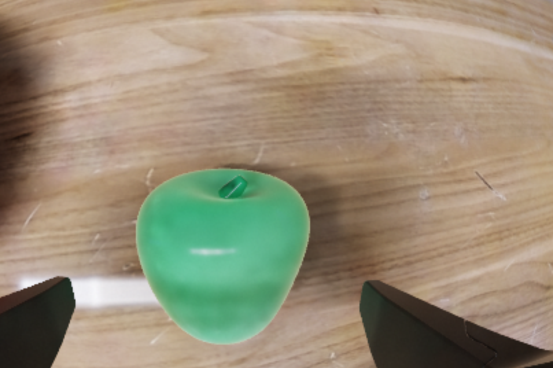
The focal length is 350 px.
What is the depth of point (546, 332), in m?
0.20
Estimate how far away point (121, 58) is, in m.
0.18
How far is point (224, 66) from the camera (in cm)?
18.6
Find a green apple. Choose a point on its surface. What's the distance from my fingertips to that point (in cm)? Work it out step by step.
Where the fingertips would meet: at (213, 300), depth ~ 9.5 cm
Green apple: at (228, 221), depth ~ 11.1 cm
Forward = object depth - fingertip depth = 11.1 - 9.5 = 1.6 cm
Right of the fingertips ~ 0.4 cm
Down from the fingertips ~ -2.2 cm
Distance = sqrt(forward**2 + right**2 + down**2) = sqrt(1.6**2 + 0.4**2 + (-2.2)**2) = 2.7 cm
